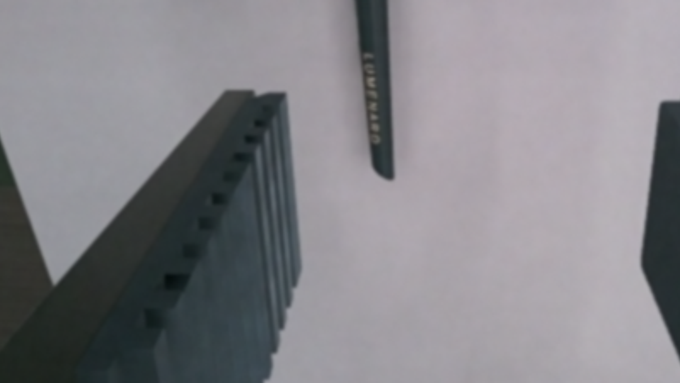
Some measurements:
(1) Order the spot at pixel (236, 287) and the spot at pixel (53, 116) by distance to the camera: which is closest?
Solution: spot at pixel (236, 287)
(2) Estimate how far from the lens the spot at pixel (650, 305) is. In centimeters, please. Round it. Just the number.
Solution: 21
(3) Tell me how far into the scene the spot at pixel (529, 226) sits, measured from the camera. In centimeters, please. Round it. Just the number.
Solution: 19
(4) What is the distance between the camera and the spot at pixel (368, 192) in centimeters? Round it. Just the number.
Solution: 19
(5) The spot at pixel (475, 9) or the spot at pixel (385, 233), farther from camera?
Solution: spot at pixel (385, 233)
